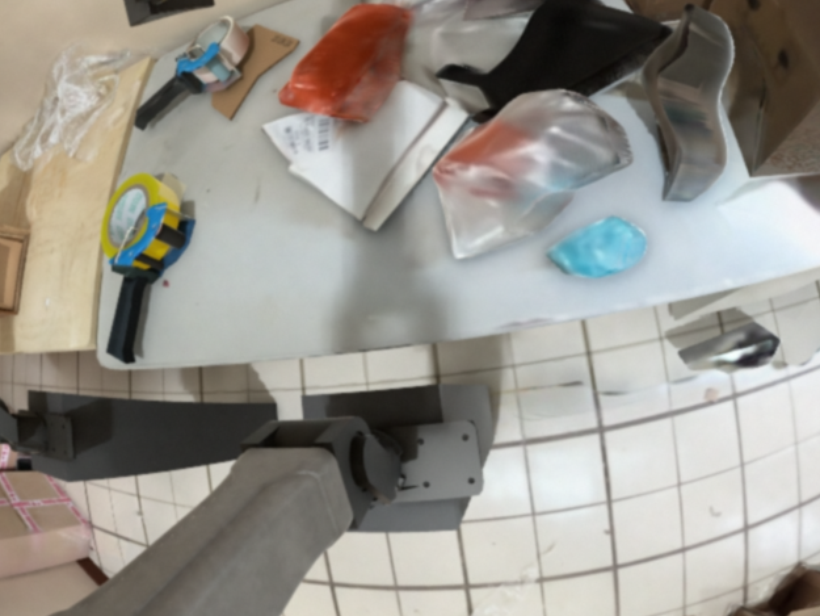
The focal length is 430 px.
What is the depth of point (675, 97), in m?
0.321
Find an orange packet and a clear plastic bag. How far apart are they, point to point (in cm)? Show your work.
Orange packet: pixel (357, 79), depth: about 44.8 cm
Clear plastic bag: pixel (493, 175), depth: about 36.8 cm
Difference across the image: about 19.7 cm
Depth difference = 44.8 - 36.8 = 8.0 cm
Total distance = sqrt(difference across the image^2 + depth difference^2) = sqrt(19.7^2 + 8.0^2) = 21.3 cm
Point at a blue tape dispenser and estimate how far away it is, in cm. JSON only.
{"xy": [154, 233], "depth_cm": 40.8}
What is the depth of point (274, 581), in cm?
13.7
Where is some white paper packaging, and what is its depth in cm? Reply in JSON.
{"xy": [343, 147], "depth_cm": 46.2}
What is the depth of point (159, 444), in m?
0.608
